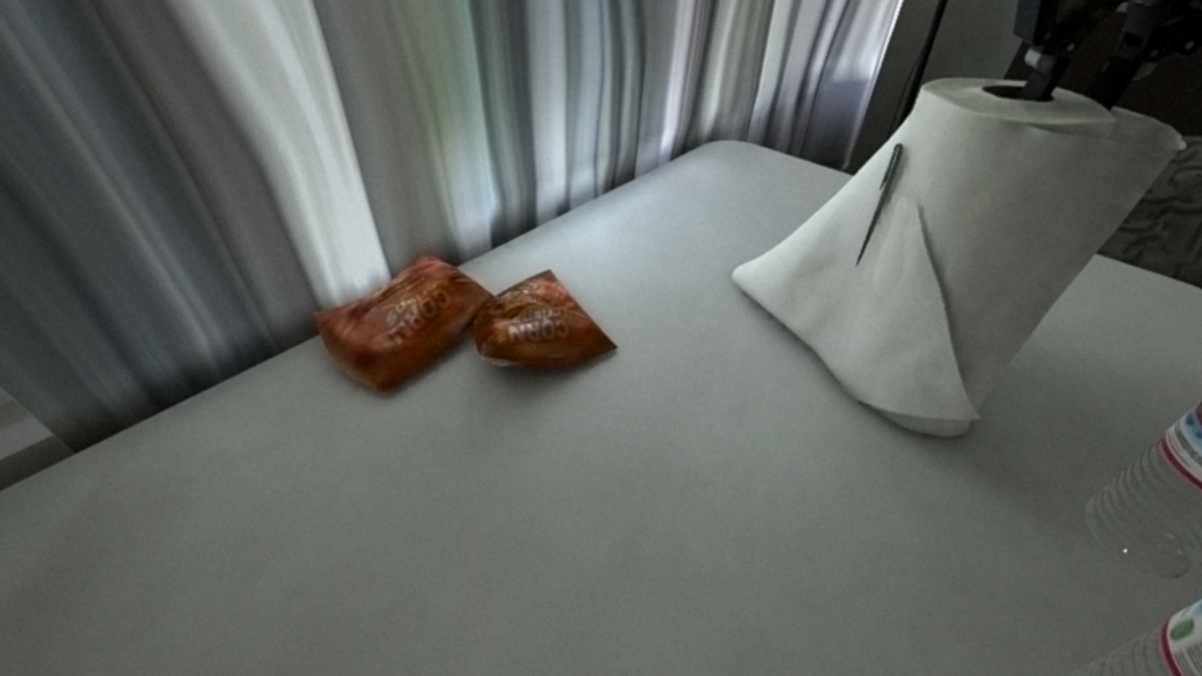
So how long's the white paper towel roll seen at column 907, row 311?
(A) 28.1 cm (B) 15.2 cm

A

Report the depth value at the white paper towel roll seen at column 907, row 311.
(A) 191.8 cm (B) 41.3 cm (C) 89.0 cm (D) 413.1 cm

B

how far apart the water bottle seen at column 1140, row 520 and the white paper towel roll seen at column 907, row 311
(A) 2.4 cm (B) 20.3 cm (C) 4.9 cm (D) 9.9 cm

B

